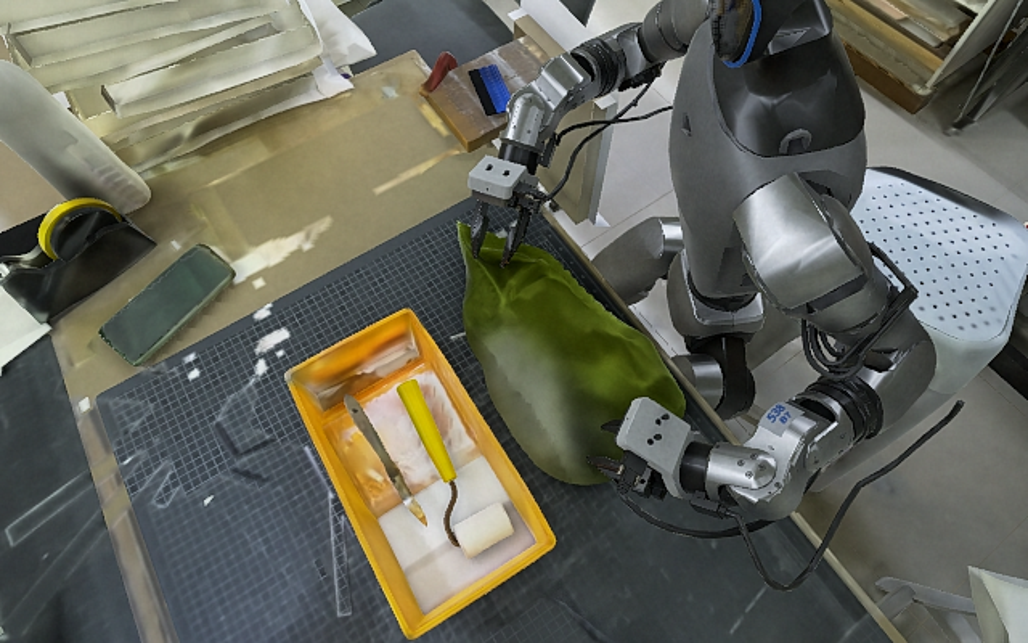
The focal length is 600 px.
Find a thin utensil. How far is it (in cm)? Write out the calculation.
Position in the image: (403, 494)
Opposite edges: (345, 394), (426, 527)
Apparent size = sqrt((426 - 345)^2 + (527 - 394)^2) = 156 px
Physical size ≈ 17.0 cm
Distance from the camera = focal length * physical size / apparent size = 600 * 17.0 / 156 = 65.4 cm
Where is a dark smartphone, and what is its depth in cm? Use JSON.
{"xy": [182, 288], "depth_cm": 75.2}
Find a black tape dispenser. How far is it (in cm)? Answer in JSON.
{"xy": [39, 293], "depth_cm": 71.9}
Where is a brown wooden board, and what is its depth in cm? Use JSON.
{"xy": [465, 118], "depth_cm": 86.6}
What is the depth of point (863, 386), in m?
0.522
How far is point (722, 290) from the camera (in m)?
0.646
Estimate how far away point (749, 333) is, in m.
0.824
